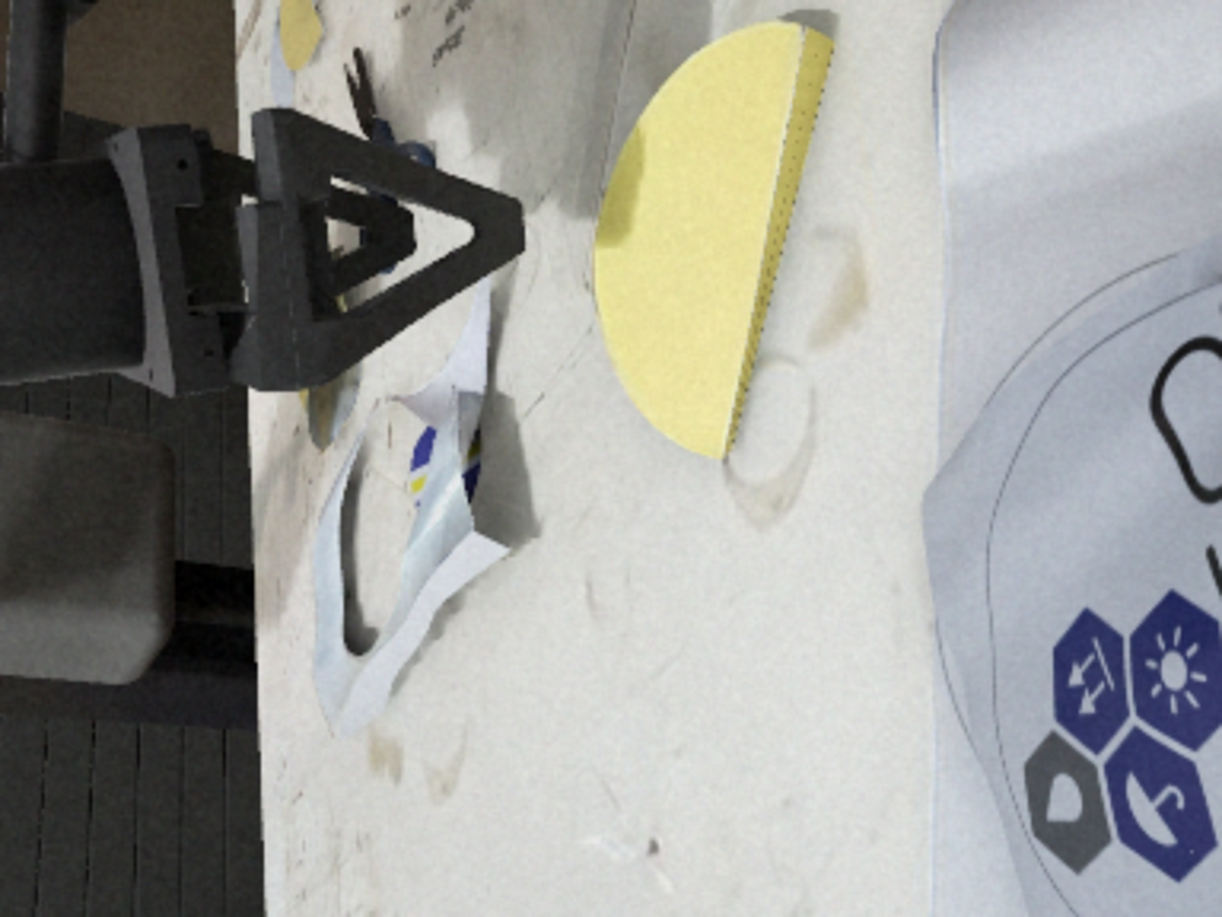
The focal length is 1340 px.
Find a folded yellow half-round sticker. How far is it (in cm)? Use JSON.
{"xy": [685, 278], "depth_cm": 38.1}
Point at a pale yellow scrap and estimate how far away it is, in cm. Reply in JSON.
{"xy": [291, 55], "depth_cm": 81.9}
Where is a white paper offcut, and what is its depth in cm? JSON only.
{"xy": [428, 558], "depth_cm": 47.9}
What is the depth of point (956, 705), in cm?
28.5
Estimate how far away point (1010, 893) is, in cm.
26.6
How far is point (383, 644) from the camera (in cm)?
51.4
